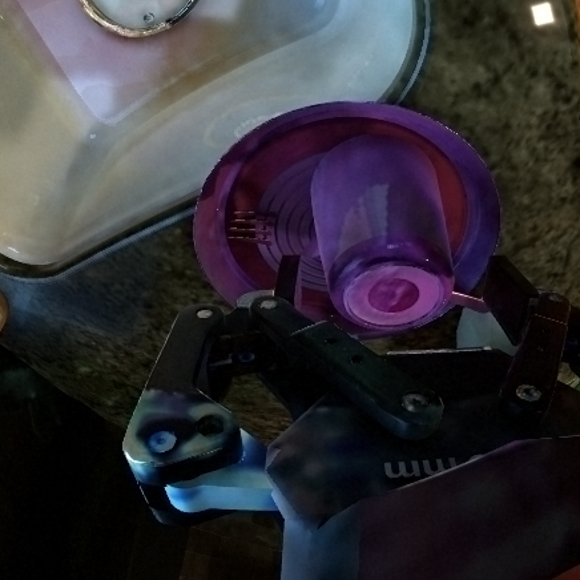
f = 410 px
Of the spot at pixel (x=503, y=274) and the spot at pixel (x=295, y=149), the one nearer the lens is the spot at pixel (x=503, y=274).
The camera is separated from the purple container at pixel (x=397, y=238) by 0.157 meters.
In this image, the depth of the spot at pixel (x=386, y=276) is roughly 0.165 meters.
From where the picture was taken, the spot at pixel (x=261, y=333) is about 0.118 meters away.
